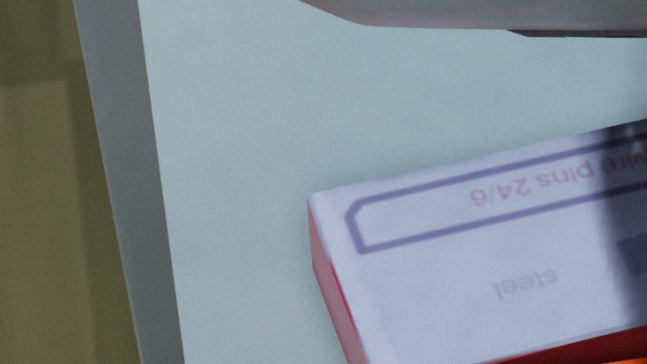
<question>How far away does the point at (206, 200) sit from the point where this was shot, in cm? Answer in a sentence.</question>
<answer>The camera's distance to the point at (206, 200) comes out to 47.9 centimetres.</answer>
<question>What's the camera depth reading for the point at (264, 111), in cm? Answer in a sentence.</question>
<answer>The picture puts the point at (264, 111) at a depth of 49.1 centimetres.</answer>
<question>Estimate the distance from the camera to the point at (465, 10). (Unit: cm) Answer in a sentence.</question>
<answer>The point at (465, 10) appears at a camera distance of 27.1 centimetres.</answer>
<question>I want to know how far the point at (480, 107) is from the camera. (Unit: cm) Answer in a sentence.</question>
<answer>From where the picture was taken, the point at (480, 107) is about 48.9 centimetres away.</answer>
